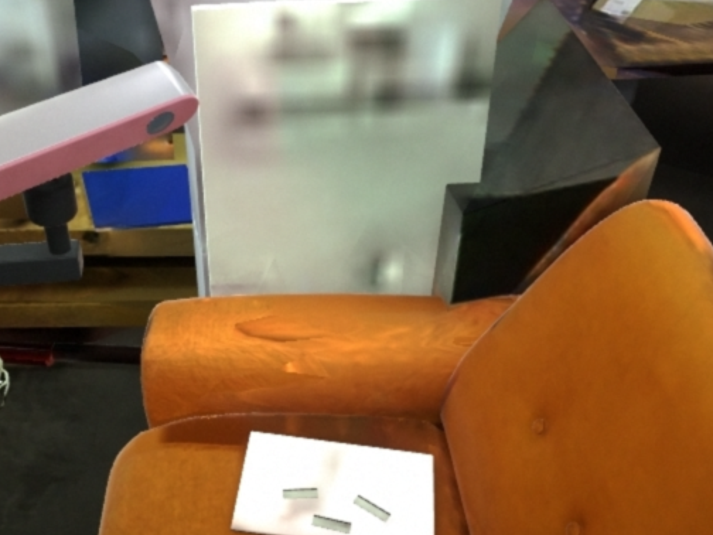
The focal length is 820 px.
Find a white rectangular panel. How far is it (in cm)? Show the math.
Location: (294, 464)
Endpoints: (240, 480), (434, 507)
Size in pixels = sqrt((434 - 240)^2 + (507 - 480)^2) = 196 px
Real size ≈ 30.0 cm
Distance = focal length * real size / size in pixels = 820 * 30.0 / 196 = 125.5 cm
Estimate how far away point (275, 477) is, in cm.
128.4
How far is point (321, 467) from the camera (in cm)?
130.2
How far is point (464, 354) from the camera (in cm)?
140.7
